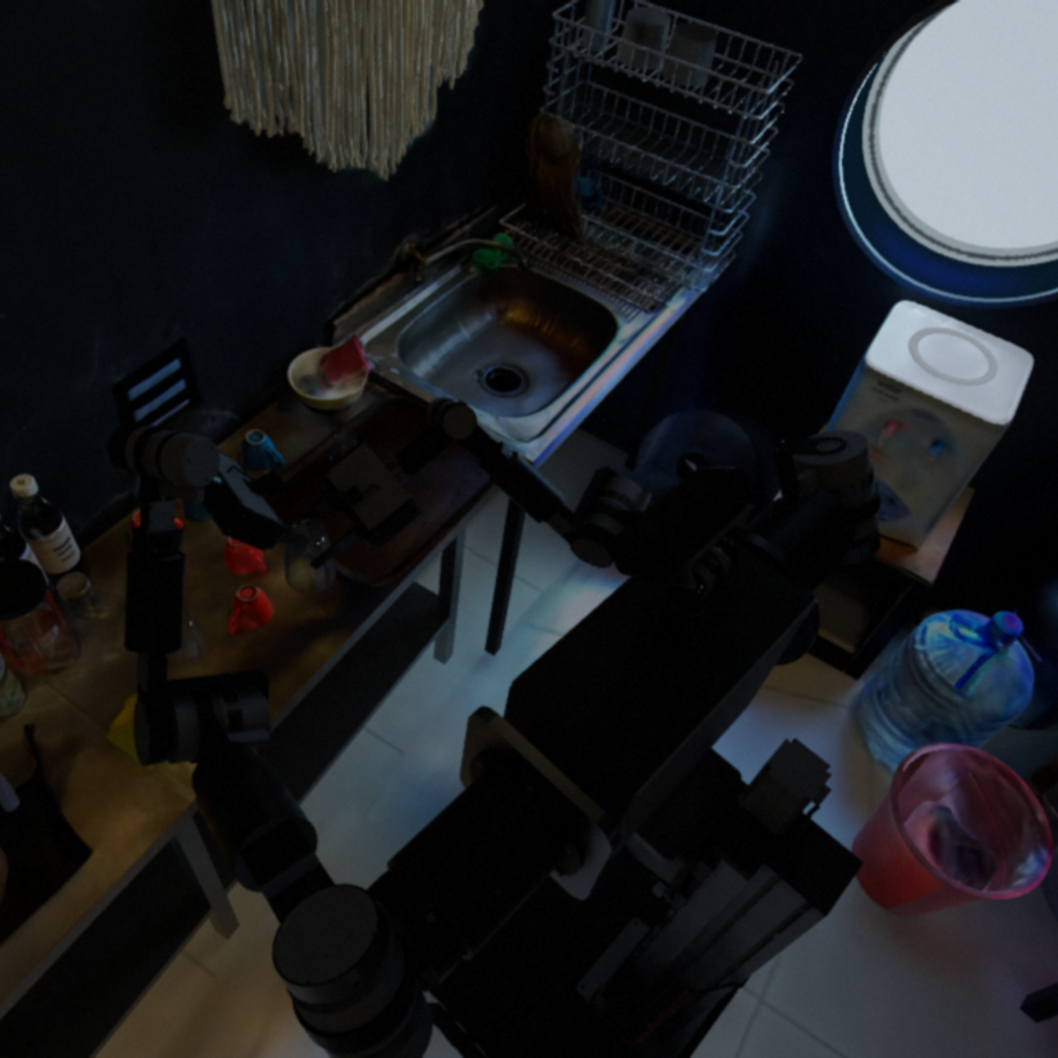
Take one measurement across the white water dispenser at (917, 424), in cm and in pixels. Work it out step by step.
Actual size ≈ 31.0 cm
Opposite edges: (846, 388), (984, 459)
Size in the image = √((984 − 846)² + (459 − 388)²) = 155 px
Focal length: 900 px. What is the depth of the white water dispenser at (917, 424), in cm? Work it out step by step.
Depth = focal length × actual size / size in the image = 900 × 31.0 / 155 = 180.0 cm
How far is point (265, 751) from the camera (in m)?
1.864
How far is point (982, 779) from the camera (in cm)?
193.1
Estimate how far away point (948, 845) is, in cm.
186.0
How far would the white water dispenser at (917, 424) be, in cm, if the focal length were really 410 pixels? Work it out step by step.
Depth = focal length × actual size / size in the image = 410 × 31.0 / 155 = 82.0 cm
